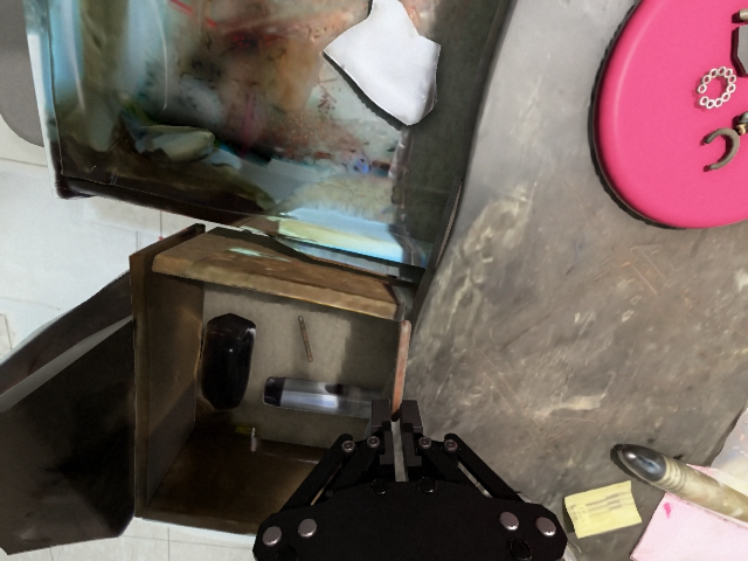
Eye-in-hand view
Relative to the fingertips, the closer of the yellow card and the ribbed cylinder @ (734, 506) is the yellow card.
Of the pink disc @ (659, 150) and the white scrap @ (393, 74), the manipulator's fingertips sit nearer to the pink disc.
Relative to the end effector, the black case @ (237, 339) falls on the left.
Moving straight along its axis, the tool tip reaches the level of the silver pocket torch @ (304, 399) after thirteen centimetres.
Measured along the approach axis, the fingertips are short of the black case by thirteen centimetres.
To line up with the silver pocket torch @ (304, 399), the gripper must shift left.
